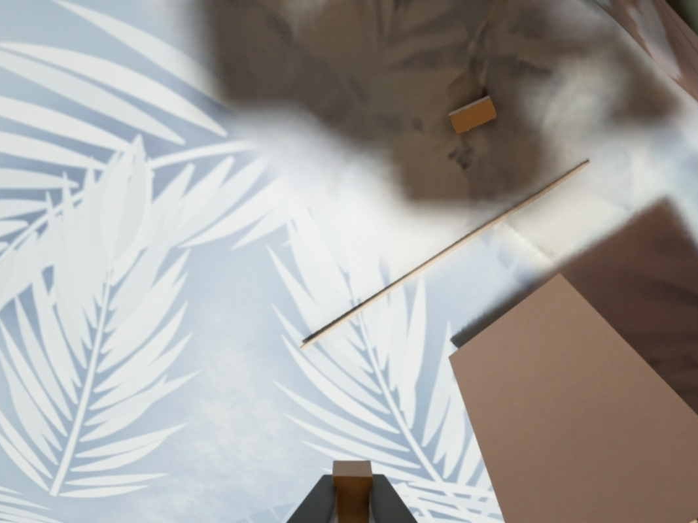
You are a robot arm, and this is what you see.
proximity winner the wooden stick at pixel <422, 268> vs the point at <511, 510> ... the point at <511, 510>
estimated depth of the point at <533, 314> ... 25.6 centimeters
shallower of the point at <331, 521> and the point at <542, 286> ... the point at <331, 521>
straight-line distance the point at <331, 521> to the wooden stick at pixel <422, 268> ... 17.8 centimeters
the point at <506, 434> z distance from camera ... 21.3 centimeters
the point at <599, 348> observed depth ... 20.9 centimeters
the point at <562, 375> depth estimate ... 21.3 centimeters
